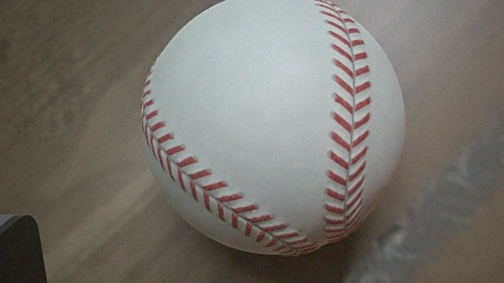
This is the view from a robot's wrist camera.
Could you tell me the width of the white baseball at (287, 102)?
2.6 inches.

